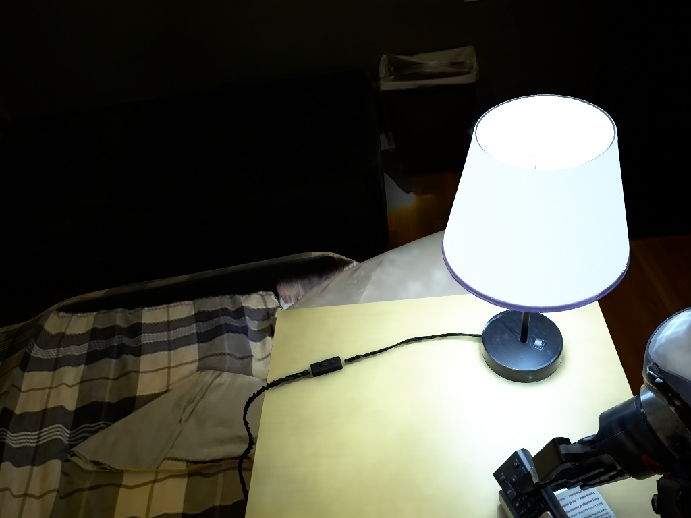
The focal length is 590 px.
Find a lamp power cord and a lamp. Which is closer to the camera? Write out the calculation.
Lamp power cord: at (247, 450), depth ≈ 110.3 cm
Lamp: at (565, 160), depth ≈ 75.7 cm
Compare the depths: 75.7 < 110.3
Closer: lamp
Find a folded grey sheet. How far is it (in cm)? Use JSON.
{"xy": [192, 436], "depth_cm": 138.3}
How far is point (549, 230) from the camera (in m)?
0.618
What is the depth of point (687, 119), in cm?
211.9
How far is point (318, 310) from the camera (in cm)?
105.5
